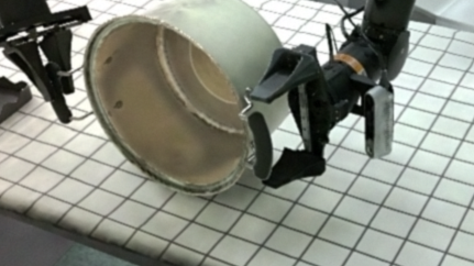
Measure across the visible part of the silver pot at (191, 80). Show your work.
True span ≈ 22.5 cm
Edge pixels: (148, 8), (201, 195)
Apparent span = √((201 - 148)² + (195 - 8)²) = 194 px
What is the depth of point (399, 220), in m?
0.821
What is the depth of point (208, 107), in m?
0.945
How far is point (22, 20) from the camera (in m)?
0.785
